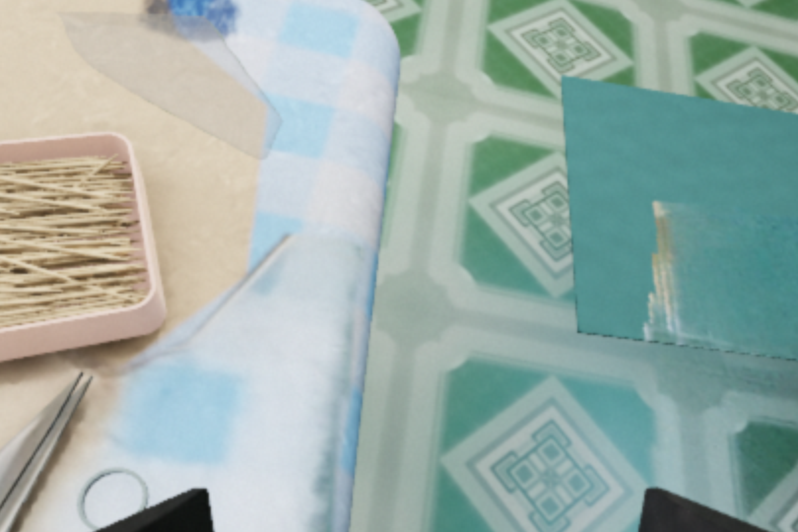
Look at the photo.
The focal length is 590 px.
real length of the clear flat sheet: 0.10 m
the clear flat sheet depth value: 0.26 m
